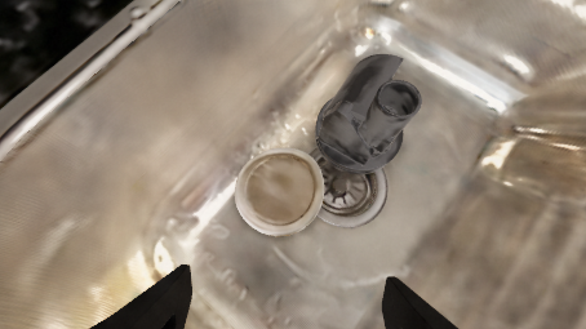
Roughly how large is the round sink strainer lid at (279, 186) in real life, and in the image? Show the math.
Physical size ≈ 9.5 cm
Edges: (279, 148), (279, 236)
Size in the image = 236 - 148 = 88 px
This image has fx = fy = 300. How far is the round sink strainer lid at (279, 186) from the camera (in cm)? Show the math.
Depth = focal length × physical size / size in the image = 300 × 9.5 / 88 = 32.4 cm
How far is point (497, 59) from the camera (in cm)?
32.3
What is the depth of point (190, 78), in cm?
22.0
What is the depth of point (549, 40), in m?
0.276
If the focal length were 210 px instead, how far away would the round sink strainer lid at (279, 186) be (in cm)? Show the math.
Depth = focal length × physical size / size in the image = 210 × 9.5 / 88 = 22.7 cm
